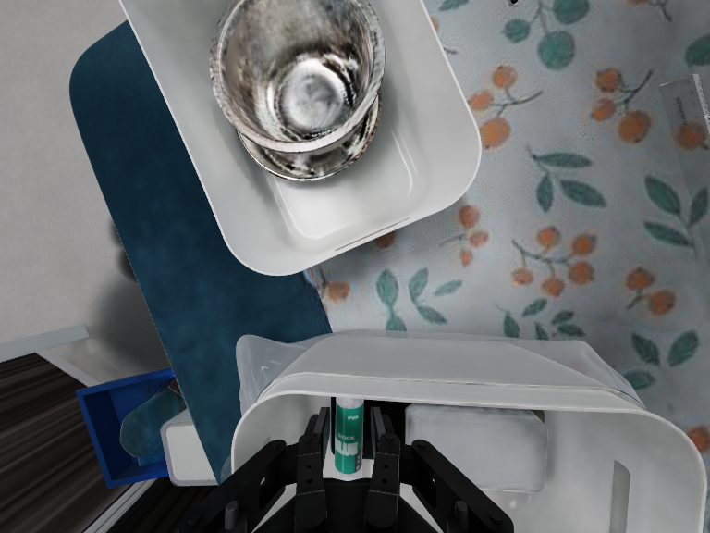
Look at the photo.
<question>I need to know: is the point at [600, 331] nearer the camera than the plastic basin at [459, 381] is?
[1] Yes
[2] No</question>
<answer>[2] No</answer>
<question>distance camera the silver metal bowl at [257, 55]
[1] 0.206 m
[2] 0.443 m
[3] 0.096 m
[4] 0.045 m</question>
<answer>[1] 0.206 m</answer>
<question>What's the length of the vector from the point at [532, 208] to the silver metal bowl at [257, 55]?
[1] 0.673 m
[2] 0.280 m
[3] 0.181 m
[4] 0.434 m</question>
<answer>[2] 0.280 m</answer>
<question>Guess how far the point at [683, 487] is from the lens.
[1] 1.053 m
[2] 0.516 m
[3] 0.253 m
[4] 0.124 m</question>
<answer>[4] 0.124 m</answer>
